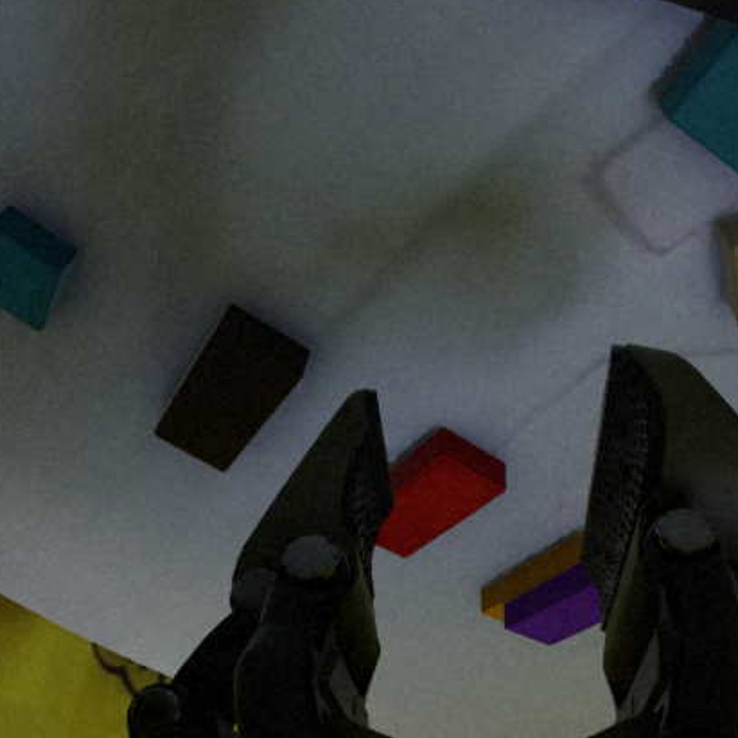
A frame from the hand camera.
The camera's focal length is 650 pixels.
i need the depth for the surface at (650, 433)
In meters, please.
Around 0.084 m.
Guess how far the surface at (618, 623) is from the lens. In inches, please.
Around 3.6 in.
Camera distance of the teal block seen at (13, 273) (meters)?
Around 0.181 m.
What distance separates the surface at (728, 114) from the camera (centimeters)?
Around 12.0 cm.
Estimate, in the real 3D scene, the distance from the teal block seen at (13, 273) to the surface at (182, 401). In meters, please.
Around 0.069 m.
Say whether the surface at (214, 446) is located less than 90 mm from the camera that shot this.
No.
